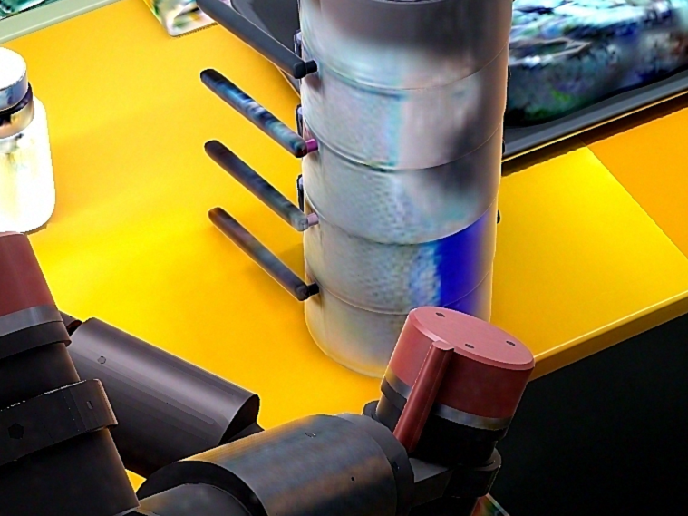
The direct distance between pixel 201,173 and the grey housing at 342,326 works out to 0.20 metres.
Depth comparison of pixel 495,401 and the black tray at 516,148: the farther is the black tray at 516,148.
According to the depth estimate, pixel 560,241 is 1.52 metres from the camera.
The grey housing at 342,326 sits 1.42 metres from the camera.
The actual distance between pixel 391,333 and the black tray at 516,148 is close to 0.21 metres.
